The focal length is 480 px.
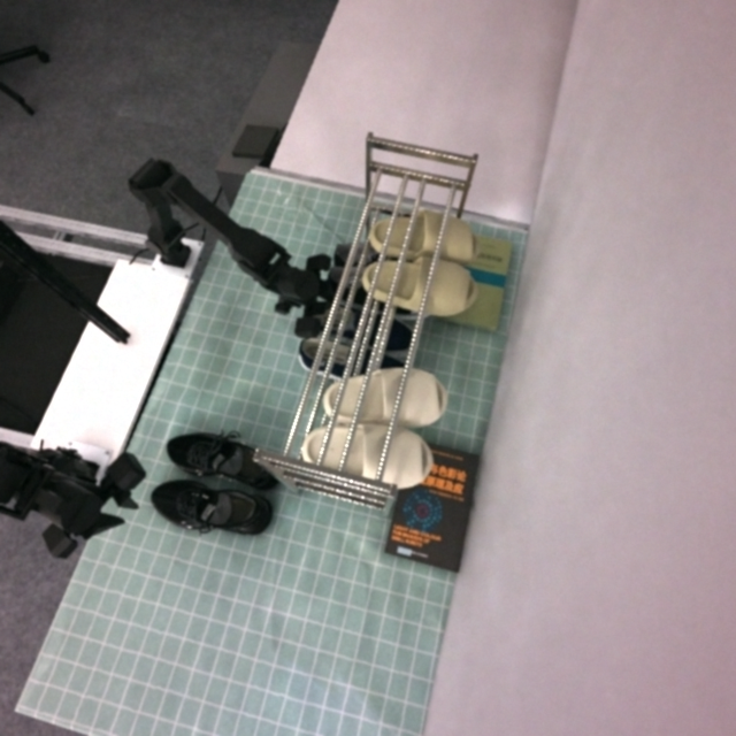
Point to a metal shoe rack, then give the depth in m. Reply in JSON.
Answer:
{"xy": [294, 475], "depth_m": 0.892}

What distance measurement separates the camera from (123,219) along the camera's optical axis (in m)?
2.234

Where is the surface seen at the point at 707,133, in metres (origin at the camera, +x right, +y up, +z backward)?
(0.327, 0.225, -0.461)

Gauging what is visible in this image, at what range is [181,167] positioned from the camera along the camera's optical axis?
2337mm

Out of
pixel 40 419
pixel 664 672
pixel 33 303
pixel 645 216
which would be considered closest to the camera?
pixel 664 672

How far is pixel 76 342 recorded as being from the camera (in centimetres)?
125.6

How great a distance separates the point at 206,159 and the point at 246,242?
68.36 inches

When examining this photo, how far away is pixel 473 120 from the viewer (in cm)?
147.5

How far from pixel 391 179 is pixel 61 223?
0.947m

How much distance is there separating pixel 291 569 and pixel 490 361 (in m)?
0.677

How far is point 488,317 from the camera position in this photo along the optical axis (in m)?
1.220

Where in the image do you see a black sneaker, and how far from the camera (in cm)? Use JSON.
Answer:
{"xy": [228, 455], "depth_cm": 102.1}

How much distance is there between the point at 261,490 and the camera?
108.7cm

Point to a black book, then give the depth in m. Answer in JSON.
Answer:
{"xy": [412, 535], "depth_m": 1.039}

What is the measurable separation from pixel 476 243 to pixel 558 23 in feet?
3.744

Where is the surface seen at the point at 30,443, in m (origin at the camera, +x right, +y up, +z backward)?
(-0.808, -0.180, -1.147)

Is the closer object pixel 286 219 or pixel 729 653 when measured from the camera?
pixel 729 653

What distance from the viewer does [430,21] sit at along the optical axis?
162.1 cm

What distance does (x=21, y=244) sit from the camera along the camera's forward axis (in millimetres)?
844

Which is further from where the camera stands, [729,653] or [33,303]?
[33,303]
